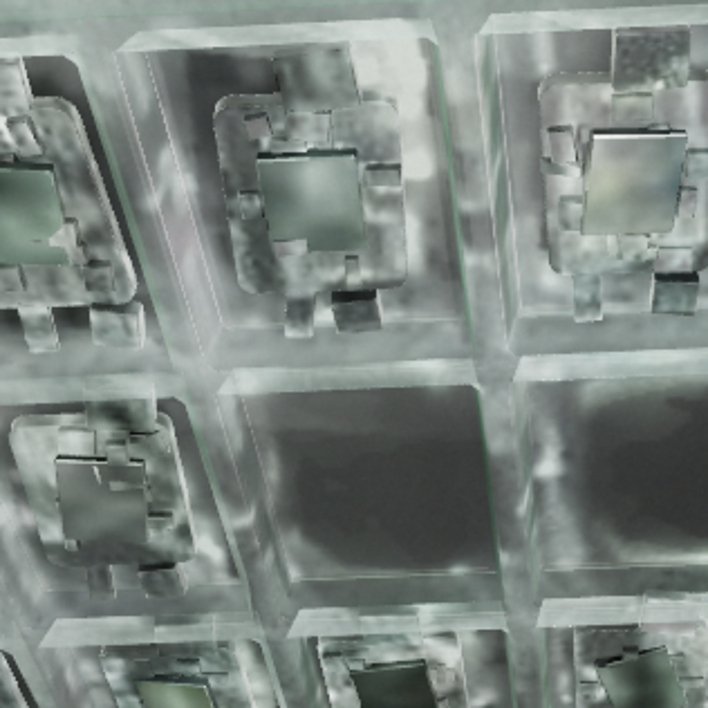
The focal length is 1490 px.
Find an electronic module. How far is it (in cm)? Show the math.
Position in the image: (101, 516)
Opposite edges: (35, 520), (185, 487)
Apparent size = √((185 − 35)² + (520 − 487)²) = 154 px
Real size ≈ 3.1 cm
Distance from the camera = focal length × real size ÷ apparent size = 1490 × 3.1 ÷ 154 = 30.0 cm
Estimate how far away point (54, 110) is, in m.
0.226
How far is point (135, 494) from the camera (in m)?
0.280
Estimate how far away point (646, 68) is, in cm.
22.3
